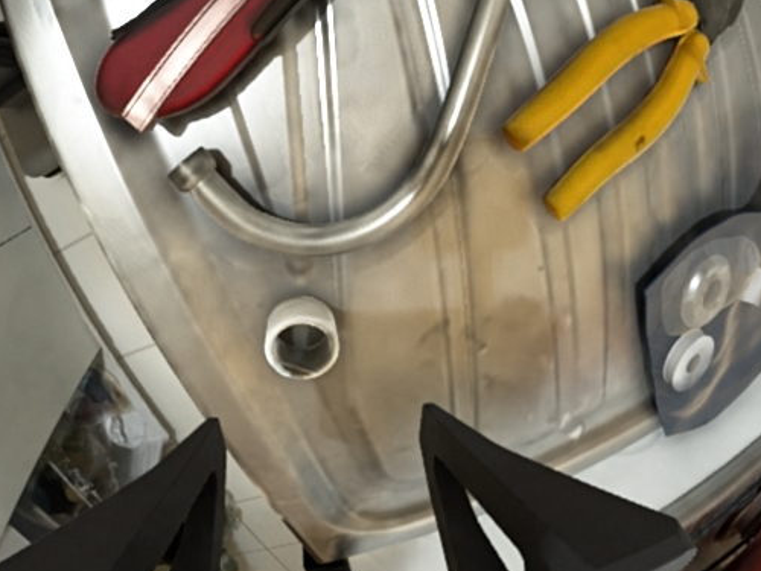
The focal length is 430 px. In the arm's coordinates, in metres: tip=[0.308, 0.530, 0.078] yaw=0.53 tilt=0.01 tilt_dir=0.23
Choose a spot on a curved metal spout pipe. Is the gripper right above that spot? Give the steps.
Curved metal spout pipe: at (448, 137)
Spot straight below the gripper: (311, 302)
Gap right in the image: about 0.053 m
Gap up in the image: about 0.070 m
Image right, in the arm's axes = (cos(yaw), sin(yaw)) = (cos(0.53), sin(0.53)) = (0.863, 0.506)
Image up, in the arm's axes = (-sin(yaw), cos(yaw)) = (-0.506, 0.863)
Move = gap right * image right + gap up * image up = 0.053 * (0.863, 0.506) + 0.070 * (-0.506, 0.863) = (0.010, 0.087) m
Goal = tip + move = (0.308, 0.530) + (0.010, 0.087) = (0.318, 0.617) m
Distance to move = sqrt(0.010^2 + 0.087^2) = 0.088 m
Lined up (within 0.02 m)? 0.088 >= 0.02, so no
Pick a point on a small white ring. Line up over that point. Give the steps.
Small white ring: at (320, 361)
Spot straight below the gripper: (311, 302)
Gap right in the image: about 0.002 m
Gap up in the image: about -0.020 m
Image right, in the arm's axes = (cos(yaw), sin(yaw)) = (cos(0.53), sin(0.53)) = (0.863, 0.506)
Image up, in the arm's axes = (-sin(yaw), cos(yaw)) = (-0.506, 0.863)
Move = gap right * image right + gap up * image up = 0.002 * (0.863, 0.506) + (-0.020) * (-0.506, 0.863) = (0.012, -0.016) m
Goal = tip + move = (0.308, 0.530) + (0.012, -0.016) = (0.320, 0.514) m
Distance to move = sqrt(0.012^2 + (-0.016)^2) = 0.02000 m
Already lined up (within 0.02 m)? 0.02000 >= 0.02, so no
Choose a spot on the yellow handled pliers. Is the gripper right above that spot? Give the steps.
Yellow handled pliers: at (706, 0)
Spot straight below the gripper: (311, 302)
Gap right in the image: about 0.203 m
Gap up in the image: about 0.157 m
Image right, in the arm's axes = (cos(yaw), sin(yaw)) = (cos(0.53), sin(0.53)) = (0.863, 0.506)
Image up, in the arm's axes = (-sin(yaw), cos(yaw)) = (-0.506, 0.863)
Move = gap right * image right + gap up * image up = 0.203 * (0.863, 0.506) + 0.157 * (-0.506, 0.863) = (0.096, 0.238) m
Goal = tip + move = (0.308, 0.530) + (0.096, 0.238) = (0.404, 0.768) m
Distance to move = sqrt(0.096^2 + 0.238^2) = 0.257 m
Lined up (within 0.02 m)? 0.257 >= 0.02, so no
